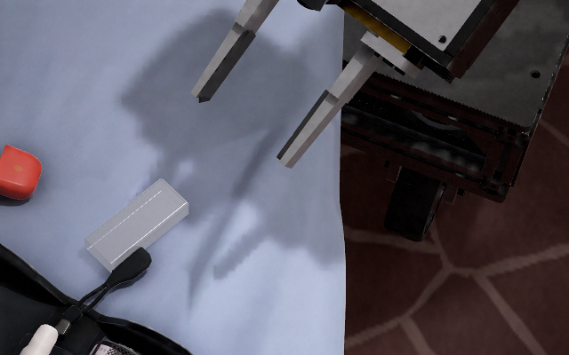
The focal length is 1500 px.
How far is the clear plastic container located at 118,246 to the red cap located at 23,174 (m)? Number only.
0.07

Please determine whether the clear plastic container located at 118,246 is closer to the camera than the spot at 502,28.
Yes

How much depth separates the spot at 364,39 from the spot at 374,121 (m)? Number only.
0.71

